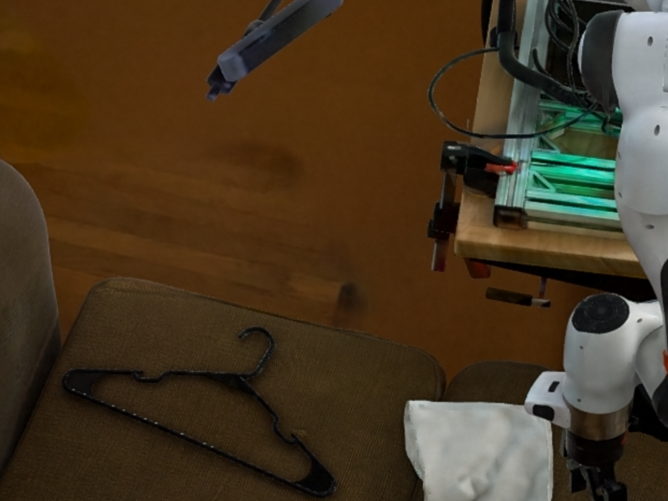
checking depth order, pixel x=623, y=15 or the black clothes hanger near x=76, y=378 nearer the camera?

pixel x=623, y=15

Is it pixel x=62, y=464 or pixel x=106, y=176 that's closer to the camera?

pixel x=62, y=464

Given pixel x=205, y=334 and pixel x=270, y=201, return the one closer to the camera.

pixel x=205, y=334

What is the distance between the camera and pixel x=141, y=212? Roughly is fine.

5.4 metres

